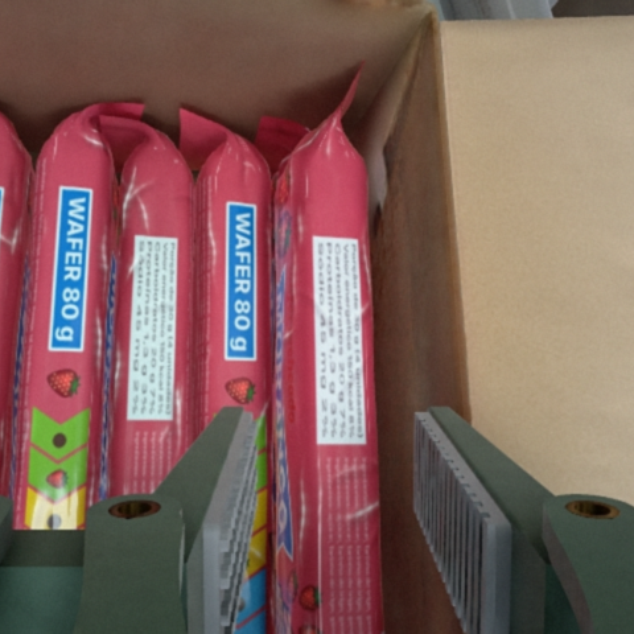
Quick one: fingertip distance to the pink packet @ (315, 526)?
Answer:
Measured at the fingertips, my distance to the pink packet @ (315, 526) is 6.1 centimeters.
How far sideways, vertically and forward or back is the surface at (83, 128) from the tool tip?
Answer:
Your fingertips get to the surface at (83, 128) if you move the hand 8.6 centimeters to the left, 8.8 centimeters up and 11.9 centimeters forward.
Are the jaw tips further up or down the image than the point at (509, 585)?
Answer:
The jaw tips are further up in the image.
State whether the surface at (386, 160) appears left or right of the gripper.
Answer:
The side of the gripper that the surface at (386, 160) is on is the right.
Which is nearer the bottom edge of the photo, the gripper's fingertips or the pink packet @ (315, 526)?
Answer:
The pink packet @ (315, 526) is closer to the bottom edge than the gripper's fingertips.
